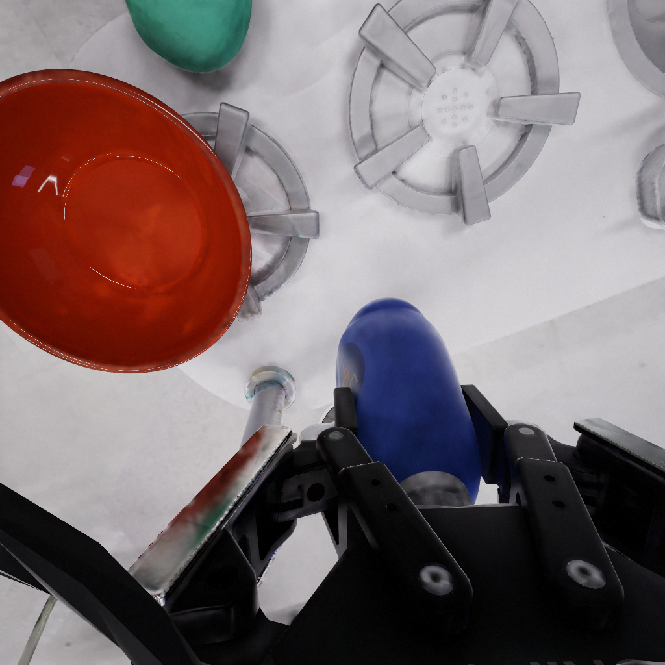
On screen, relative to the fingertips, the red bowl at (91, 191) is higher.
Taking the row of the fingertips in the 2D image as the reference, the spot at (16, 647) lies below it.
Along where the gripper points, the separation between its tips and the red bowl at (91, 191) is 4.5 inches.
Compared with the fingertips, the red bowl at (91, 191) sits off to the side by 7.0 inches left.
